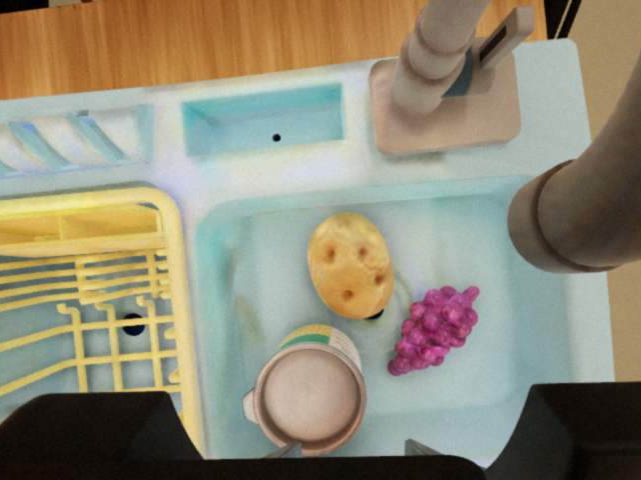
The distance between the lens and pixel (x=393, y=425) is 9.7 in.
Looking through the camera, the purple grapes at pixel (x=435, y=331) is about 8.9 in away.
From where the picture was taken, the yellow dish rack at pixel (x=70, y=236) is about 8.5 in away.
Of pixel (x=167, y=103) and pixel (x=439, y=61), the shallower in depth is pixel (x=439, y=61).
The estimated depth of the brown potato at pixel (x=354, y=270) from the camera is 9.0 in.
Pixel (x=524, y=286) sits 9.4 in from the camera.
